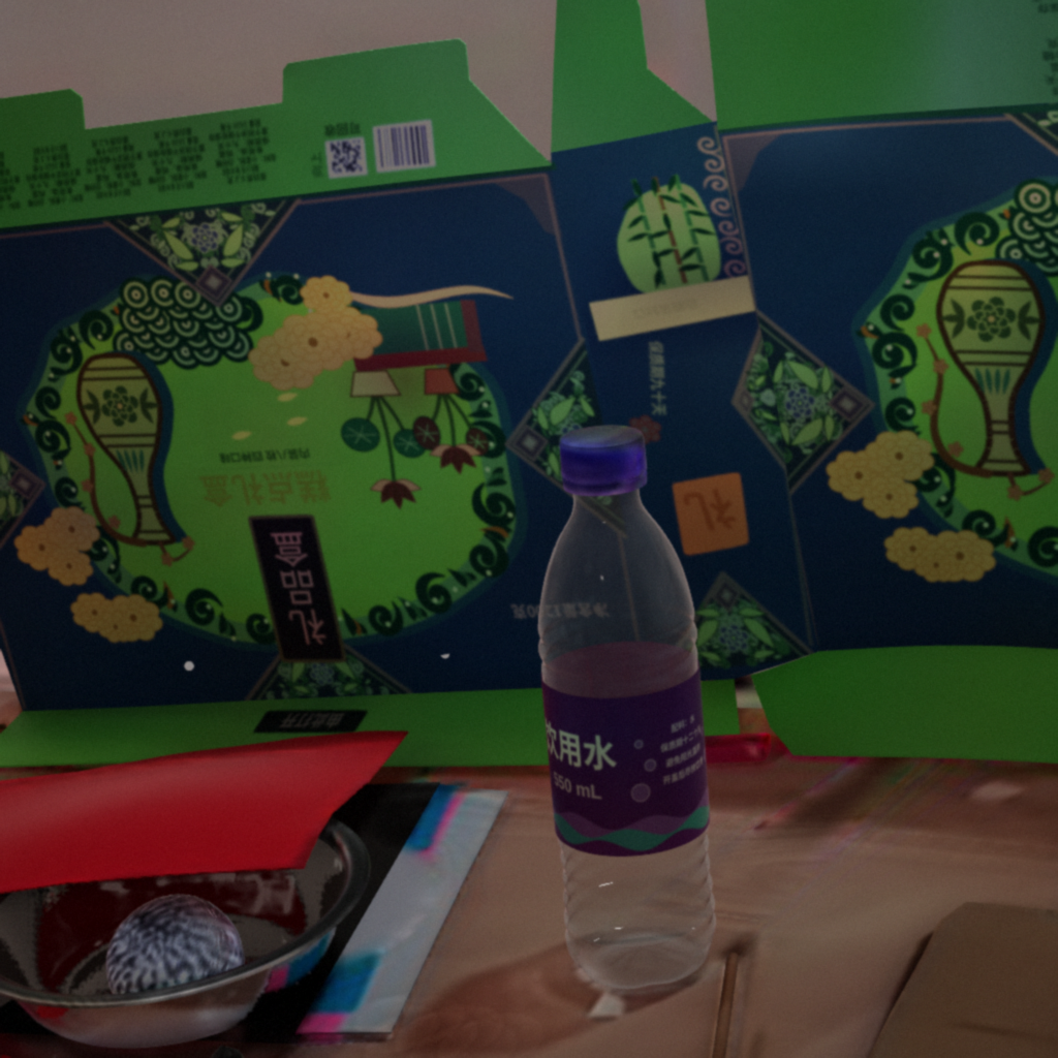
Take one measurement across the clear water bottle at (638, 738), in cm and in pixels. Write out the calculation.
Actual size ≈ 6.2 cm
Edges: (547, 745), (704, 733)
Size in the image = √((704 − 547)² + (745 − 733)²) = 157 px
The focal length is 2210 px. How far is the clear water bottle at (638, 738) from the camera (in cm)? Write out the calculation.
Depth = focal length × actual size ÷ size in the image = 2210 × 6.2 ÷ 157 = 87.3 cm
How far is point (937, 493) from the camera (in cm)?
105.8
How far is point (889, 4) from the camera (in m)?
0.96
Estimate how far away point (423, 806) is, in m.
1.06
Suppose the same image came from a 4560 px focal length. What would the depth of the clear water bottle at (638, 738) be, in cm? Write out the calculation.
Depth = focal length × actual size ÷ size in the image = 4560 × 6.2 ÷ 157 = 180.1 cm
